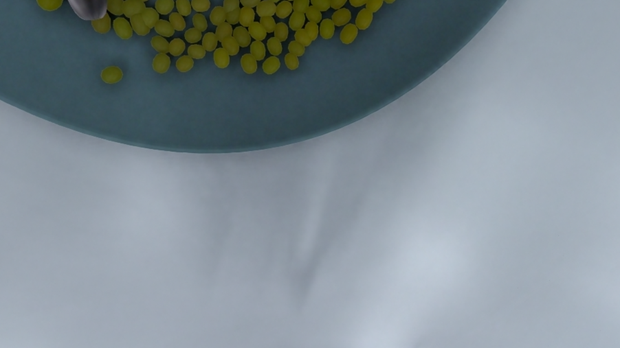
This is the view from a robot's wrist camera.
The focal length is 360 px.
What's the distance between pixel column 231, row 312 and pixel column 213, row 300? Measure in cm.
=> around 1.2cm
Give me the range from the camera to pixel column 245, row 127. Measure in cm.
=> around 10.3cm
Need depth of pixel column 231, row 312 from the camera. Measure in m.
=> around 0.166m
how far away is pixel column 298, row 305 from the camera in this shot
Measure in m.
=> around 0.171m
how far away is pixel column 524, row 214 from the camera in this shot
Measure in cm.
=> around 16.5cm
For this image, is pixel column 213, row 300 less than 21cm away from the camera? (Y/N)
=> Y
